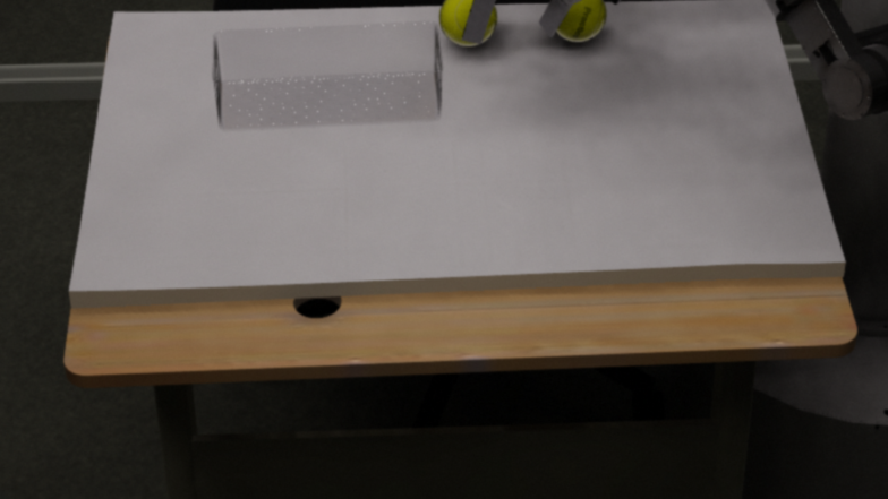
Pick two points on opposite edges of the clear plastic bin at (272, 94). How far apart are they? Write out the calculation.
Actual span ~ 11.9 cm
Opposite edges: (325, 26), (329, 126)
Span in pixels = sqrt((329 - 325)**2 + (126 - 26)**2) = 100 px
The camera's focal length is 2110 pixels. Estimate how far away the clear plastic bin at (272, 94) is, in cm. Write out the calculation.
Distance = focal length * actual span / span in pixels = 2110 * 11.9 / 100 = 251.1 cm
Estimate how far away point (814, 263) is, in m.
2.175
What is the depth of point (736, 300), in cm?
215.9
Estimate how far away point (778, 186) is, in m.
2.279
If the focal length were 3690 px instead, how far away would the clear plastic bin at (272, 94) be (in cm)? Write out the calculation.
Distance = focal length * actual span / span in pixels = 3690 * 11.9 / 100 = 439.1 cm
